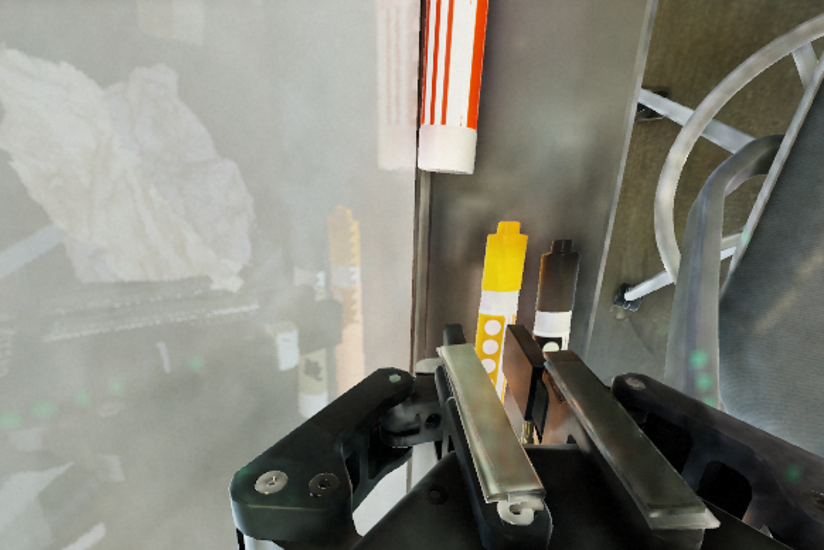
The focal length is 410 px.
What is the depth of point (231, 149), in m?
0.090
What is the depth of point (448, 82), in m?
0.158
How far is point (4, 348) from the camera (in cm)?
6.0
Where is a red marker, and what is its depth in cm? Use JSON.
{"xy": [442, 95], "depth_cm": 16.0}
